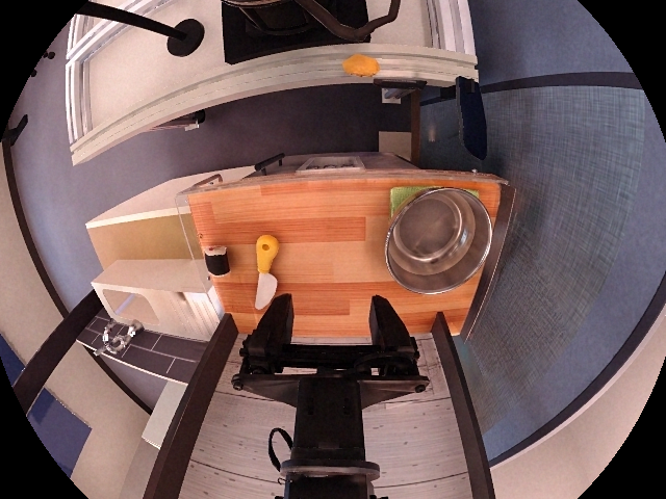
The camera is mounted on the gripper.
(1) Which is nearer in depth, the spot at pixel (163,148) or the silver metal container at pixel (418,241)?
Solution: the silver metal container at pixel (418,241)
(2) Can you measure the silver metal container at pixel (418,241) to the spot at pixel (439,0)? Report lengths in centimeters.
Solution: 29.6 centimetres
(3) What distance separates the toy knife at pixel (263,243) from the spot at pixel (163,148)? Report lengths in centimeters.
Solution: 81.2 centimetres
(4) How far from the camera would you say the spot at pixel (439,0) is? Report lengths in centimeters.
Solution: 14.3 centimetres
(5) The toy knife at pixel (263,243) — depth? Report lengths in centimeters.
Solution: 27.0 centimetres
